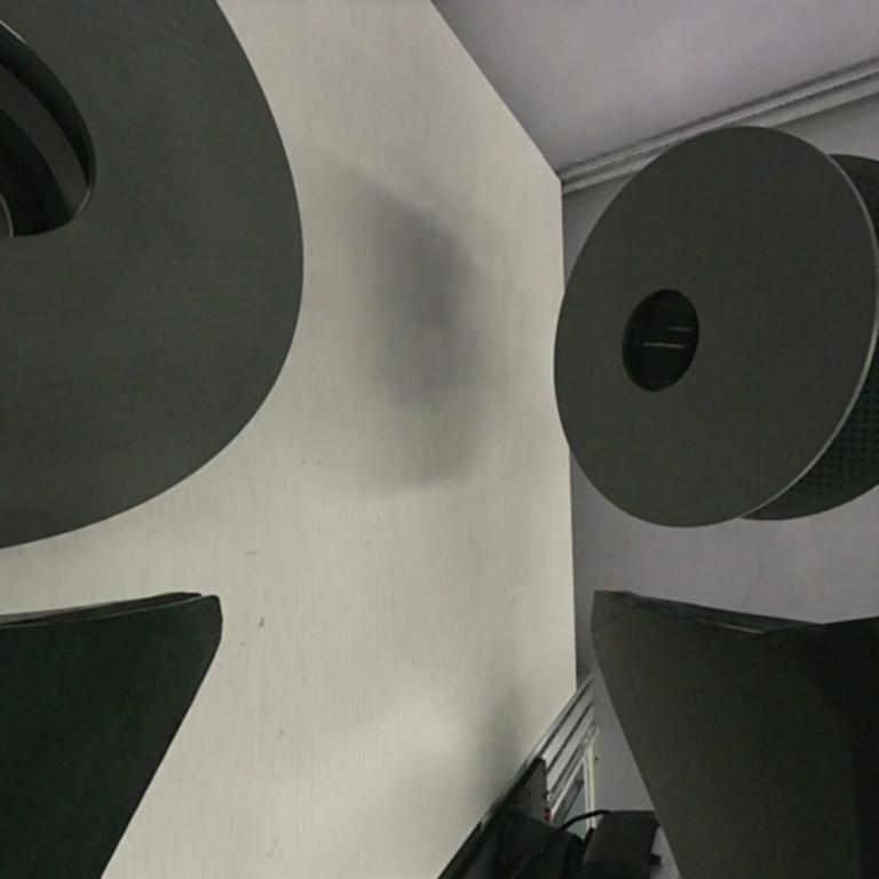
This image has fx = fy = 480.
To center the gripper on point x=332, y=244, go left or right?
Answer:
left
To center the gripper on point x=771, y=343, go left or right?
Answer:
right
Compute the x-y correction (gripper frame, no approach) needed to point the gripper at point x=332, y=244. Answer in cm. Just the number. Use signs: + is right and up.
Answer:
-5.9, 2.7
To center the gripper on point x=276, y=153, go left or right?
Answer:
left
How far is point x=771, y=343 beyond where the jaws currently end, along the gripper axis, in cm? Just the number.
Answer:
11.6
